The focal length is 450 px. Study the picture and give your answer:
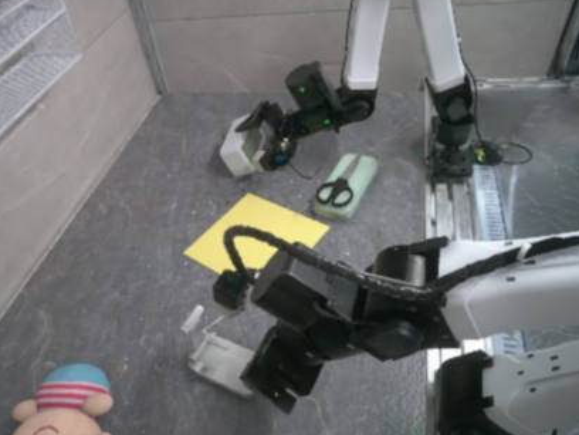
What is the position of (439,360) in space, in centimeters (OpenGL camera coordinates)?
(21.2, -20.5, -65.8)

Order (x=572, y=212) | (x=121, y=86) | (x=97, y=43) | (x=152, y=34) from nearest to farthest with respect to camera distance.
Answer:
(x=572, y=212) < (x=97, y=43) < (x=121, y=86) < (x=152, y=34)

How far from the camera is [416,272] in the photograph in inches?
14.24

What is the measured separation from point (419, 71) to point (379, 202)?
49.0 cm

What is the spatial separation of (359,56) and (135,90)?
684 millimetres

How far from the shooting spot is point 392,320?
345mm

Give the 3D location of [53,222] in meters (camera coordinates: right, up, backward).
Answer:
(-0.502, -0.011, -0.915)

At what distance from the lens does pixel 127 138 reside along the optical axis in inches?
45.81

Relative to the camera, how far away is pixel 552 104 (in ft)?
3.546

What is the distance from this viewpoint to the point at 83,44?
100.5cm

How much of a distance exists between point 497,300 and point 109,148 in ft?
3.338

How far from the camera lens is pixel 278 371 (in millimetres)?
464

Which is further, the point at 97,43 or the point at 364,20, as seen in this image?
the point at 97,43

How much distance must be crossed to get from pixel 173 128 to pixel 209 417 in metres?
0.773

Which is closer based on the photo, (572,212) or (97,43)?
(572,212)

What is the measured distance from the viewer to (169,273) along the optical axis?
0.797m

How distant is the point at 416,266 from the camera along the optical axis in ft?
1.200
